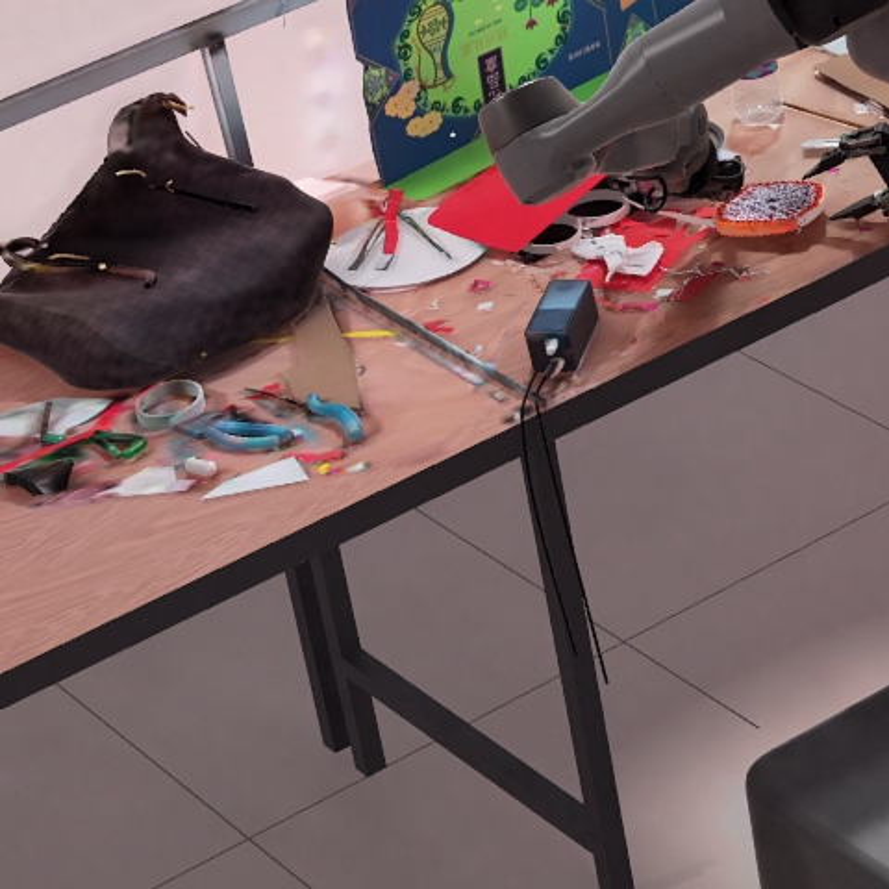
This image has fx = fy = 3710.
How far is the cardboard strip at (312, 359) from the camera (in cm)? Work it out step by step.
Actual size ≈ 8.5 cm
Edges: (281, 374), (347, 344)
Size in pixels = sqrt((347 - 281)^2 + (374 - 344)^2) = 72 px
Distance = focal length * actual size / size in pixels = 3710 * 8.5 / 72 = 438.0 cm
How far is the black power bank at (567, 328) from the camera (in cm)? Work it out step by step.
Actual size ≈ 7.1 cm
Edges: (533, 314), (589, 338)
Size in pixels = sqrt((589 - 533)^2 + (338 - 314)^2) = 61 px
Distance = focal length * actual size / size in pixels = 3710 * 7.1 / 61 = 431.8 cm
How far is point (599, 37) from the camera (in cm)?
467.1
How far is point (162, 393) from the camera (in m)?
4.14
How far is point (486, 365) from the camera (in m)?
4.08
